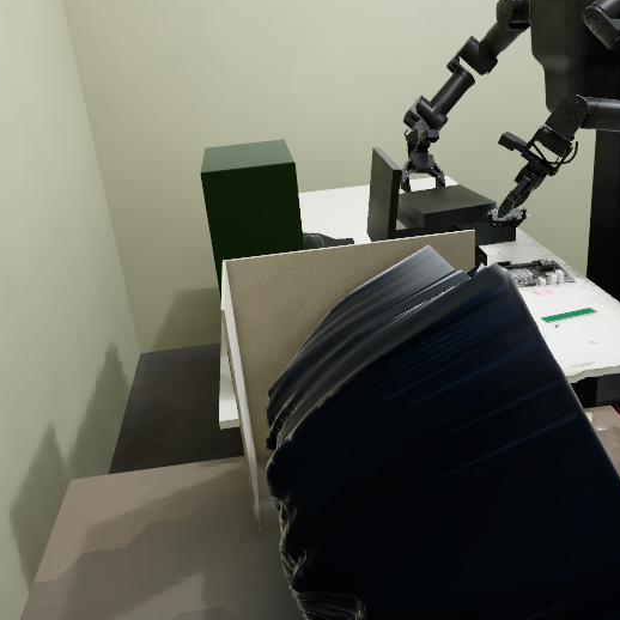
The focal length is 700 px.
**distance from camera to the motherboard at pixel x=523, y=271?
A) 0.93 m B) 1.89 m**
B)

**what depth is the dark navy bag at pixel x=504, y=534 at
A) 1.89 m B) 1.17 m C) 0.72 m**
C)

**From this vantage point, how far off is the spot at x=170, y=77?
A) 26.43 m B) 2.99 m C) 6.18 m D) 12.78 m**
B)

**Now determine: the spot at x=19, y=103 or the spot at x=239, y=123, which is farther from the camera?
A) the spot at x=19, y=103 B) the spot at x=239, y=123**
B)

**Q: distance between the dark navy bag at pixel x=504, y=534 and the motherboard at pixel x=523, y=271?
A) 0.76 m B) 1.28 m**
B)

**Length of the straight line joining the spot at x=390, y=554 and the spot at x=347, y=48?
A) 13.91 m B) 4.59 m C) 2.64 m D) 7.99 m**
C)

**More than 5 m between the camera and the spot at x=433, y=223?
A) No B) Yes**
A)

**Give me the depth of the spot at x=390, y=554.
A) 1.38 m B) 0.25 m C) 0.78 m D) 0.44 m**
C)

